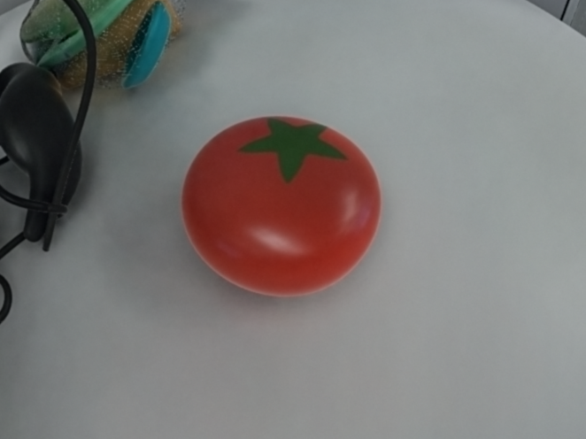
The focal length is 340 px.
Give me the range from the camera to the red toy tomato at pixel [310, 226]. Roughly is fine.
roughly 8cm
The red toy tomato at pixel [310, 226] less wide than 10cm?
yes
